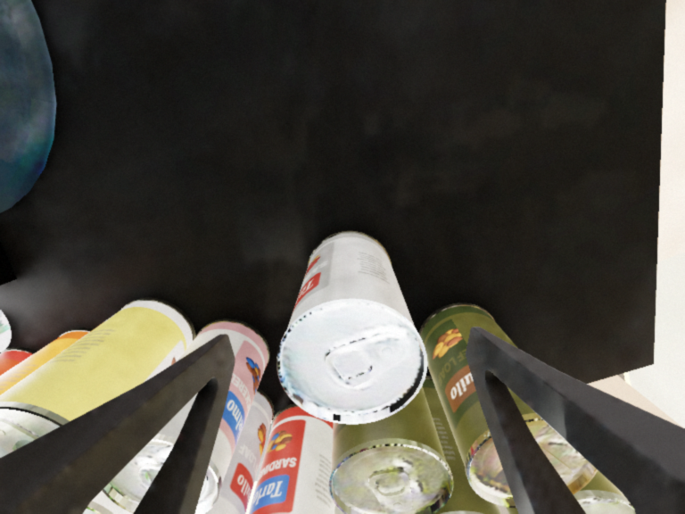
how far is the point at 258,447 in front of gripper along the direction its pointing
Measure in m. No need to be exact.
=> About 0.03 meters.
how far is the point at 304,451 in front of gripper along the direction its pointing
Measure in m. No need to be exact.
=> About 0.03 meters.
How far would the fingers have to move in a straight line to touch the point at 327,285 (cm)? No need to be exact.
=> About 2 centimeters.
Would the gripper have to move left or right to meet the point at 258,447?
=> Left.
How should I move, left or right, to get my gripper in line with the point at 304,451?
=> Left.
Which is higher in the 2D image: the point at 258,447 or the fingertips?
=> The fingertips.
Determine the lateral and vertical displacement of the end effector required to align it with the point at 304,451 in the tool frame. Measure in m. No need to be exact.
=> 0.03 meters to the left and 0.12 meters down.
